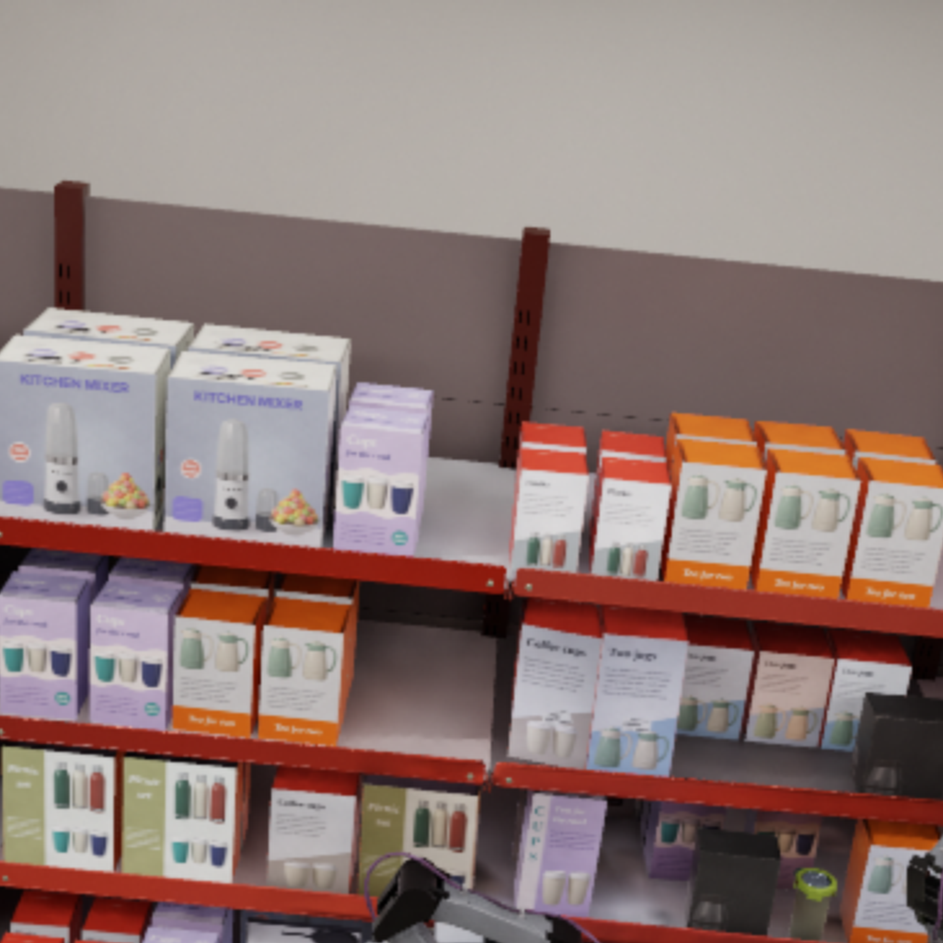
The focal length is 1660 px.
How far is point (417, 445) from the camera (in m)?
2.68
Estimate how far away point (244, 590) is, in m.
2.94
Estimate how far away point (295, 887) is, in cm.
301.0
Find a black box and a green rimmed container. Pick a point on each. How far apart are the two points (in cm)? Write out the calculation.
Black box: at (716, 887), depth ≈ 297.6 cm
Green rimmed container: at (812, 915), depth ≈ 298.0 cm
Offset in the image plane ≈ 18.0 cm
Depth offset = 298.0 - 297.6 = 0.4 cm
Total distance = √(offset in the image plane² + depth offset²) = √(18.0² + 0.4²) = 18.0 cm
